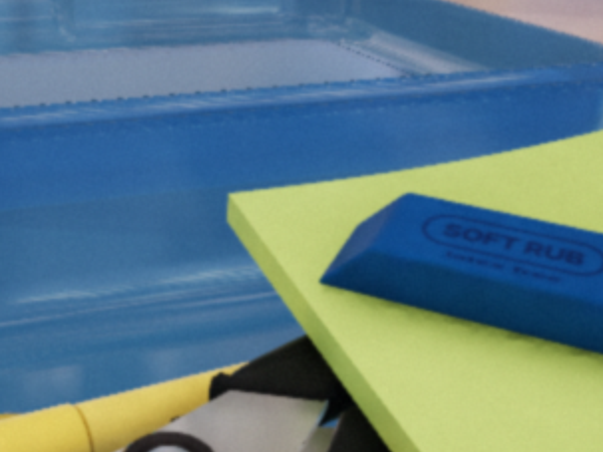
Q1. i need the depth for the surface at [438, 178]
(Unit: m) Digits only.
A1. 0.182

Q2. Who's farther from the camera here, the surface at [277, 263] or the surface at [582, 142]?
A2. surface at [582, 142]

Q3. What depth would a depth sensor at the camera report for the surface at [540, 22]? (Unit: m) Digits only.
A3. 0.373

Q4. Which of the surface at [440, 196] and the surface at [213, 379] is the camera farther from?
A4. surface at [440, 196]

Q5. At what distance from the camera does the surface at [305, 311] appear? (Unit: m) Digits only.
A5. 0.148

Q6. What's the distance between the surface at [277, 263] and the surface at [440, 196]? (Unit: m) Digits only.
A6. 0.035

Q7. How far is the surface at [582, 142] away from the surface at [540, 22]? (Unit: m) Digits only.
A7. 0.190

